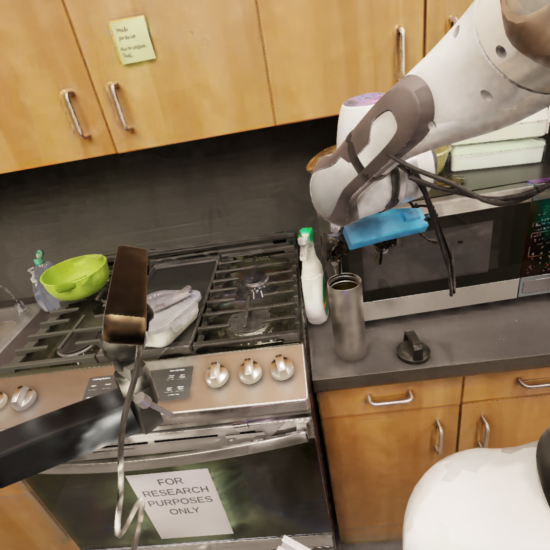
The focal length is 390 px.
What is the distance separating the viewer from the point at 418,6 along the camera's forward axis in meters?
0.810

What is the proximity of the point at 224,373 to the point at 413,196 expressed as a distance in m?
0.527

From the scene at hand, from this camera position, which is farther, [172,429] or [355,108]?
[172,429]

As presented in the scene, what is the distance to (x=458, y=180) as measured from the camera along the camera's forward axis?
2.995 feet

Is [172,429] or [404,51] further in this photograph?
[172,429]

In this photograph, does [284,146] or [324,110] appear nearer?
[324,110]

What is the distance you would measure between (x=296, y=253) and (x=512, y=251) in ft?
1.971

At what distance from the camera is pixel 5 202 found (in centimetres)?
133.5

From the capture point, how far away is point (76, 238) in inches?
55.01

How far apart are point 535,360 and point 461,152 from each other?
20.23 inches

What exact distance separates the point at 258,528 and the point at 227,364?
0.560 m

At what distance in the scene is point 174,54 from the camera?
2.813ft

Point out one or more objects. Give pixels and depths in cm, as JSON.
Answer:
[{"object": "stove grate", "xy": [295, 318], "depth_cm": 93.5}, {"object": "dark round lid", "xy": [413, 347], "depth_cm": 85.8}, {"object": "green bowl", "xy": [73, 272], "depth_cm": 129.2}, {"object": "silver thermos bottle", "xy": [354, 333], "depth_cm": 87.4}]

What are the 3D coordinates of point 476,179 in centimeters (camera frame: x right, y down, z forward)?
(48.0, -22.8, 92.9)

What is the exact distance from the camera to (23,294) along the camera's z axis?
151.7 centimetres

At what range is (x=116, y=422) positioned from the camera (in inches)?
15.30

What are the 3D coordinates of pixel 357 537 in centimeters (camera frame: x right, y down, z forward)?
(26.4, 84.0, 125.0)

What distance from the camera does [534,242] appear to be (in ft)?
2.979
